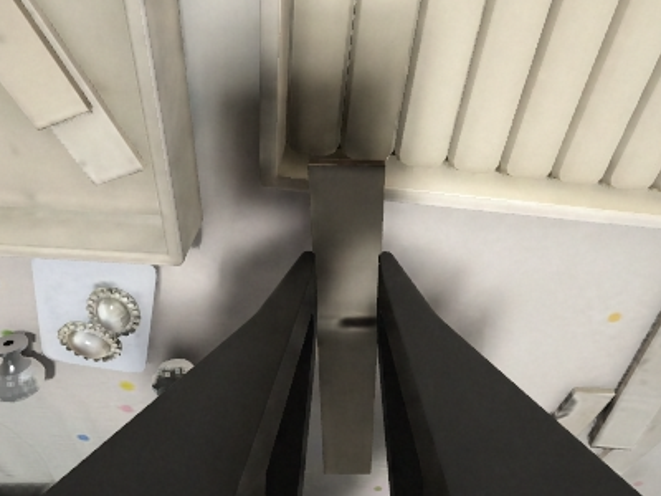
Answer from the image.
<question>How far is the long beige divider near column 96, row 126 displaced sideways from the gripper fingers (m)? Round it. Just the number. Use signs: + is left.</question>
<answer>0.07</answer>
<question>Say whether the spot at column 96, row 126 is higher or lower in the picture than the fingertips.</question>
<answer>higher</answer>
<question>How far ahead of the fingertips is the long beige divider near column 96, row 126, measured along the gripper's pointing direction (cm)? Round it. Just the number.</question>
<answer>3</answer>
